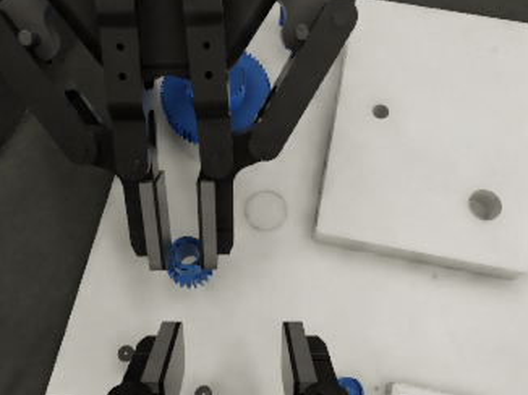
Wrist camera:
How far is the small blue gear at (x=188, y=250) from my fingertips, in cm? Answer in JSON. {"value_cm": 6.8}
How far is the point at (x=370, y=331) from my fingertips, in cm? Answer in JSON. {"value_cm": 9.9}
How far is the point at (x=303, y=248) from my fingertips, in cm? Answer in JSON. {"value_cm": 10.0}
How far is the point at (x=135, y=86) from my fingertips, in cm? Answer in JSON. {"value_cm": 9.6}
